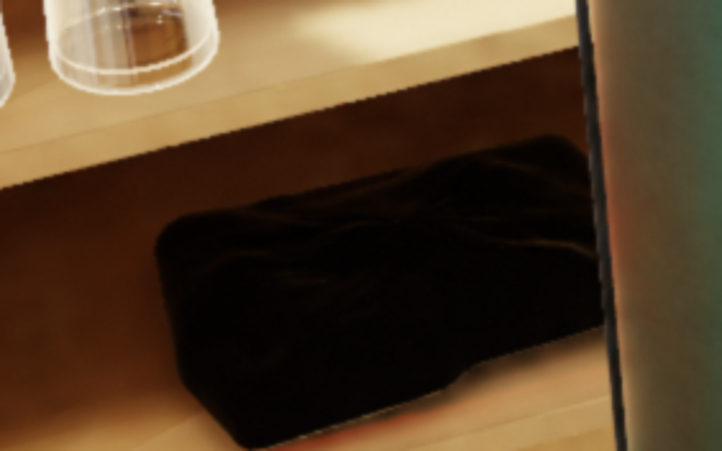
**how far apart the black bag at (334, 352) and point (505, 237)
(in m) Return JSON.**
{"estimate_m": 0.13}

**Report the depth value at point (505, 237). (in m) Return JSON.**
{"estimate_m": 2.09}

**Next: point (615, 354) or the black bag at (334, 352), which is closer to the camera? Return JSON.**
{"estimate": "point (615, 354)"}

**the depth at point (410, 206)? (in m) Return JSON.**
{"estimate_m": 2.11}

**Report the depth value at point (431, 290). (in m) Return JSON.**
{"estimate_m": 2.05}

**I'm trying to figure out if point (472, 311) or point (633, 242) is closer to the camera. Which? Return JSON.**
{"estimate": "point (633, 242)"}

